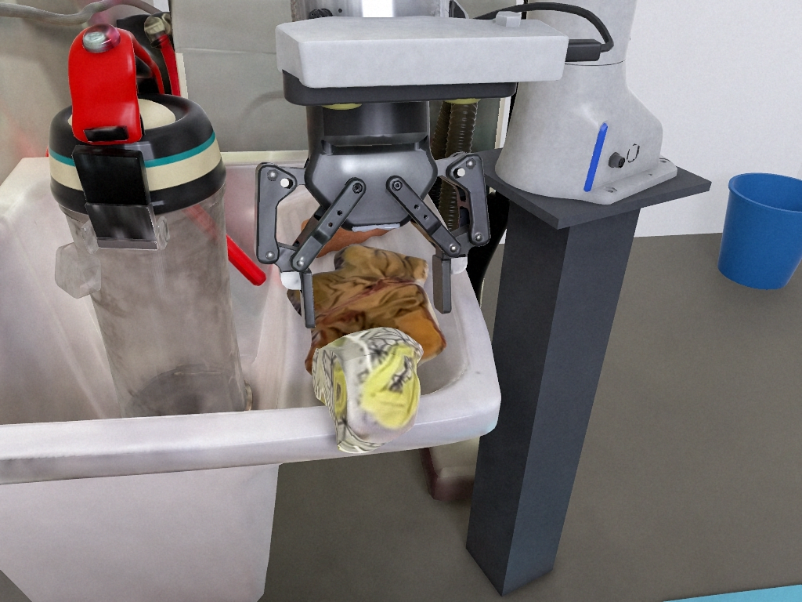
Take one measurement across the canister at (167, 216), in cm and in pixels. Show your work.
Physical size ≈ 14.2 cm
Opposite edges: (69, 229), (224, 210)
Size in the image = √((224 − 69)² + (229 − 210)²) = 156 px
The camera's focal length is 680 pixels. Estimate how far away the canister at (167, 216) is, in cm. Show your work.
Distance from the camera = focal length × physical size ÷ size in the image = 680 × 14.2 ÷ 156 = 61.9 cm
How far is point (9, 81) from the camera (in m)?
0.791
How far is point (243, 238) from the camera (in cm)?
85.7
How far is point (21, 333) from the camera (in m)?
0.664
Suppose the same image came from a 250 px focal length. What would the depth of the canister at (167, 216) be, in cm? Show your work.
Distance from the camera = focal length × physical size ÷ size in the image = 250 × 14.2 ÷ 156 = 22.8 cm
